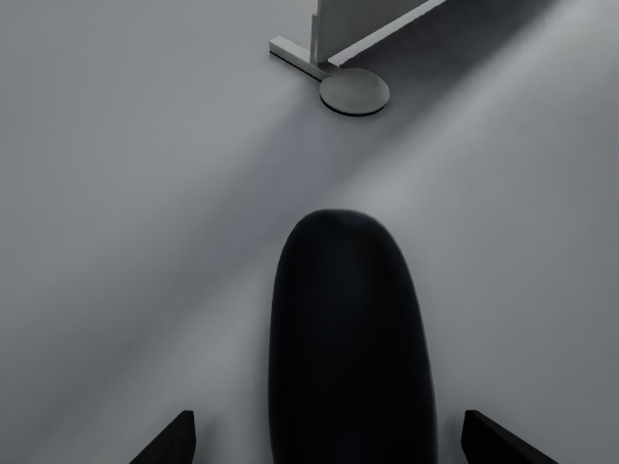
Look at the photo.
What's the left-right, up-down, front-back correction to get the jaws on the spot at pixel (358,108) in centimeters? No need to be exact. Use signs: + is right and down and forward.
Answer: [3, -12, 12]
How big a vertical shift, in the end effector's frame, aims the gripper at the spot at pixel (287,50) in centimeters? No need to be exact. Use signs: + is down.
Answer: -17
Are the gripper fingertips closer than 5 centimetres to the spot at pixel (349,229)?
Answer: No
Relative to the gripper, is the spot at pixel (287,50) on the left?
Answer: Yes
